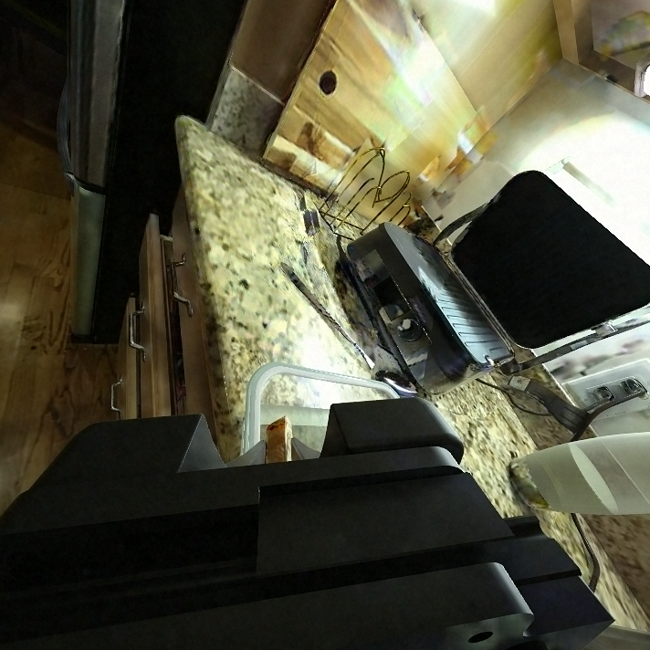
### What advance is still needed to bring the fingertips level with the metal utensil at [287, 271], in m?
0.242

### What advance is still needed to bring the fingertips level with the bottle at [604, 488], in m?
0.052

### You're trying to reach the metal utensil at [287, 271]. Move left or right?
right

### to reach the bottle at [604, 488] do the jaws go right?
Yes.

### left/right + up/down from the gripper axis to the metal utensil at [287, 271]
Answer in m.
right by 0.018, then up by 0.037

